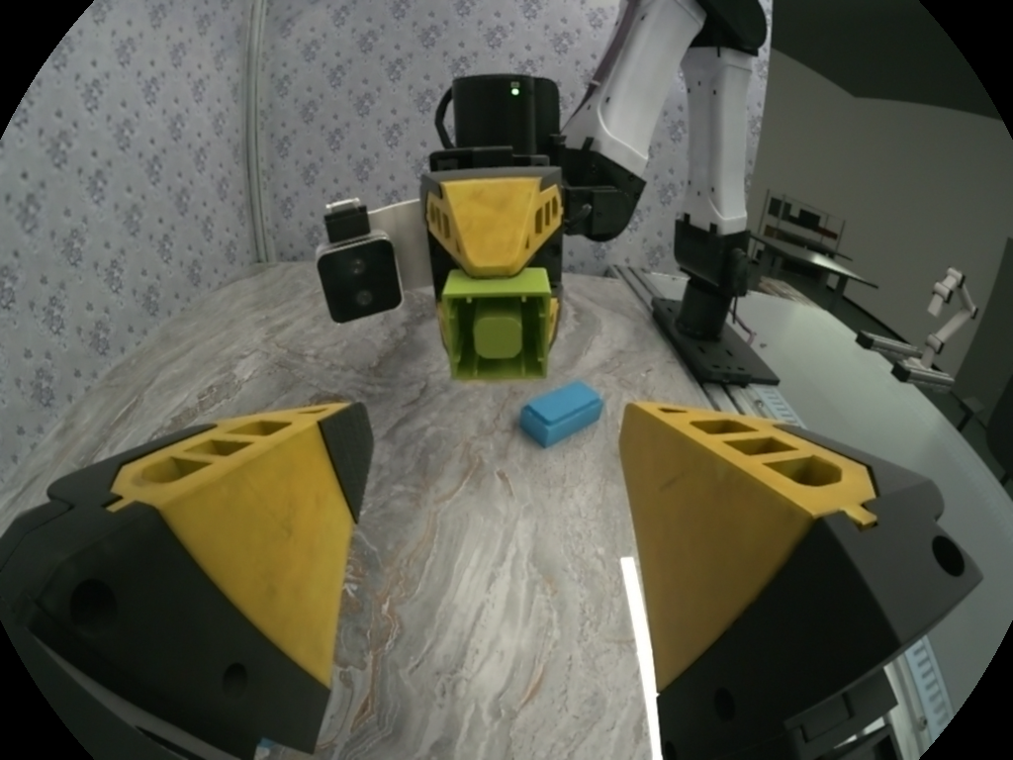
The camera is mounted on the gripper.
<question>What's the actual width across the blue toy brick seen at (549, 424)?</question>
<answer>about 3.7 centimetres</answer>
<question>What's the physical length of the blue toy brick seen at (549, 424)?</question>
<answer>about 6.7 centimetres</answer>
